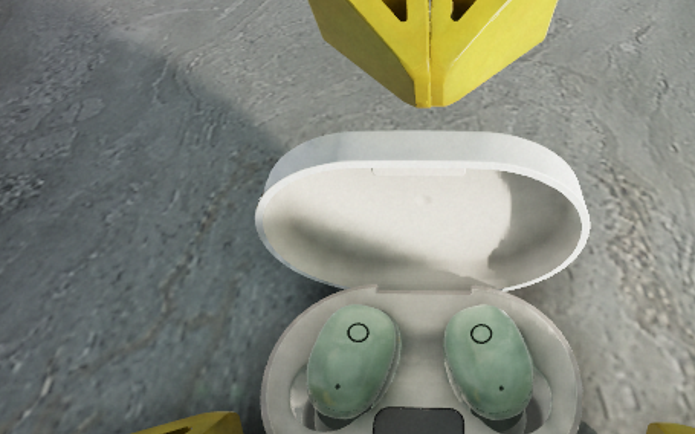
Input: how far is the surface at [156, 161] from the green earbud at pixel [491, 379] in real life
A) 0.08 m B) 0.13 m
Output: B)
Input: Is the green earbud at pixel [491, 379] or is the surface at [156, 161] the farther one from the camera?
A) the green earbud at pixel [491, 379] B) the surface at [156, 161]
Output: B)
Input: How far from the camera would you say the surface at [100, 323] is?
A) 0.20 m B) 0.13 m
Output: B)
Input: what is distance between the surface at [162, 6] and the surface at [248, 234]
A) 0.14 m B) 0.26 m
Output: A)
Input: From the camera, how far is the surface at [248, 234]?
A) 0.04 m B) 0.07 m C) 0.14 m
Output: C)
